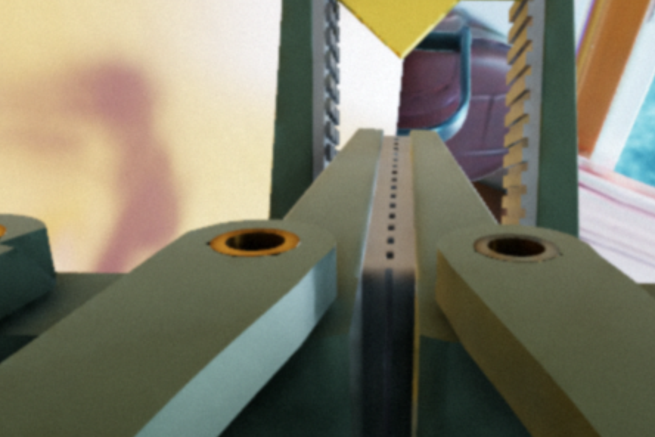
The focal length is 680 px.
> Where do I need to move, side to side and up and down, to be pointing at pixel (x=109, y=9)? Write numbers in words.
left: nine centimetres / up: three centimetres
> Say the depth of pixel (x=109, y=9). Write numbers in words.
twenty-two centimetres
